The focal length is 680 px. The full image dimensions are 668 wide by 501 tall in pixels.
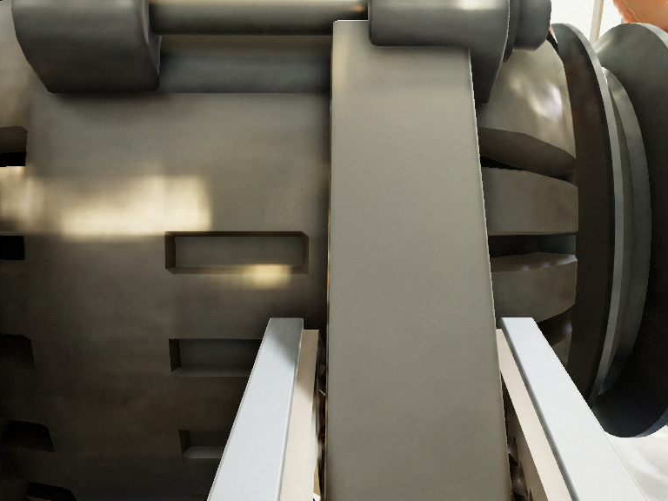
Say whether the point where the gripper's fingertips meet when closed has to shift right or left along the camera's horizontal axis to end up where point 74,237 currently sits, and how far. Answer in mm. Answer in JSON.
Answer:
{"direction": "left", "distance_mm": 43}

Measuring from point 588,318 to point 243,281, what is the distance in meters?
0.066

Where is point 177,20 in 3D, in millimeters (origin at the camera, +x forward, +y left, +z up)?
(89, 20, 30)

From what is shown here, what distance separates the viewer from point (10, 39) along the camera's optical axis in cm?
10.0

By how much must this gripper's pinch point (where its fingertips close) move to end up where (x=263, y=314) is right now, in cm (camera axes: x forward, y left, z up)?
(0.6, 1.8, 1.2)

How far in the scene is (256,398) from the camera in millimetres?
68

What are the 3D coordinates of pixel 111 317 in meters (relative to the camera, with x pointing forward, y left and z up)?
(0.094, 0.030, -0.009)

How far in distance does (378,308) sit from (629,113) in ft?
0.270

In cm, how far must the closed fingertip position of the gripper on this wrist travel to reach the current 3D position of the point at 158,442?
3.8

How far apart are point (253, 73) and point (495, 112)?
1.34 inches

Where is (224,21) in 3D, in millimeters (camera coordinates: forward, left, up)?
(89, 14, 30)

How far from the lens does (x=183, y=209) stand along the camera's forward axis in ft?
0.302

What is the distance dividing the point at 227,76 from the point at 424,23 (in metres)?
0.028

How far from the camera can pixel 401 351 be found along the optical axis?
0.223 feet

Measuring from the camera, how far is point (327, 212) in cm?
9.2

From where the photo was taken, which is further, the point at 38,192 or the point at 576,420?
the point at 38,192

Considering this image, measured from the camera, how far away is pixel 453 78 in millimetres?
82

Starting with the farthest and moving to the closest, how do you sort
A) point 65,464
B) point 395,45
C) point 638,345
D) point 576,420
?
point 638,345 > point 65,464 > point 395,45 > point 576,420

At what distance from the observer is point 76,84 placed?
94 millimetres

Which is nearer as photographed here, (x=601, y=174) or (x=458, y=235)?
(x=458, y=235)

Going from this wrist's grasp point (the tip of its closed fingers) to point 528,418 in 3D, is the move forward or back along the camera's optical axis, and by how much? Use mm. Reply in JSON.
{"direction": "back", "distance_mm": 22}

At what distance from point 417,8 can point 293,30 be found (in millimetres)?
17

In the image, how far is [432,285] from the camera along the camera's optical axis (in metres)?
0.071

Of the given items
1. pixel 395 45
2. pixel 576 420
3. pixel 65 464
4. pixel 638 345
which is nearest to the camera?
pixel 576 420

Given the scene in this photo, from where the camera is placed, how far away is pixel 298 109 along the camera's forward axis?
9.3cm

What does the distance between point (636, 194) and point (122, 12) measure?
0.090 m
